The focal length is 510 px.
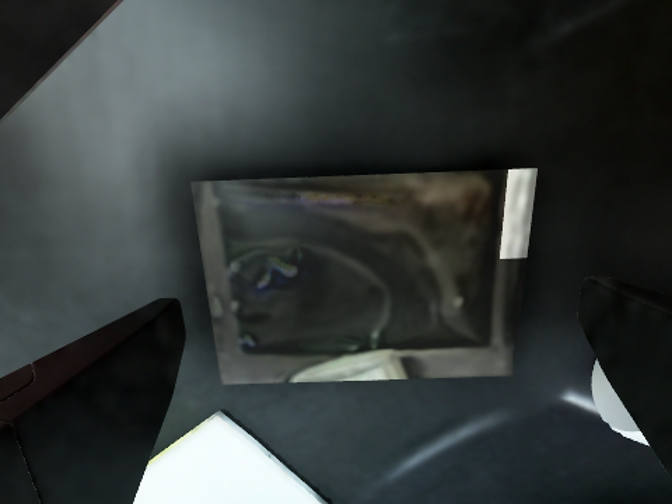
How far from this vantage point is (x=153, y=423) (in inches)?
3.71

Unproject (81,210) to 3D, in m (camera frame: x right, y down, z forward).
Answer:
(-0.064, -0.010, 0.129)

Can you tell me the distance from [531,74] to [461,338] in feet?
0.222

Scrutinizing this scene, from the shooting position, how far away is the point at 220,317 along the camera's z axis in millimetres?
137

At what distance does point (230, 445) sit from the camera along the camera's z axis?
0.156 m

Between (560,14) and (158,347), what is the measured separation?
0.109m

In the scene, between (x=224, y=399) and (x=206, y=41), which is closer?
(x=206, y=41)

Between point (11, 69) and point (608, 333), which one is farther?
point (11, 69)

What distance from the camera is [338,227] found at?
0.406ft

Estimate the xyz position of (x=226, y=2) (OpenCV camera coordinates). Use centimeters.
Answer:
(-2.4, -5.4, 11.1)

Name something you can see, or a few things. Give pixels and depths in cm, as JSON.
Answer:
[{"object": "dark packet", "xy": [394, 242], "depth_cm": 12.5}]

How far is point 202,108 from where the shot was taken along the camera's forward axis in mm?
120

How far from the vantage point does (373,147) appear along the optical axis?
0.124 metres

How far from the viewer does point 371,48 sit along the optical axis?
115mm

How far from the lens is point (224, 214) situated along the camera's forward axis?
0.409 feet

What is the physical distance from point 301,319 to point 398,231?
0.034 m

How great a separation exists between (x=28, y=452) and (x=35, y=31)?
561 millimetres

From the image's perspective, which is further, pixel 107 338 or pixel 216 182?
pixel 216 182
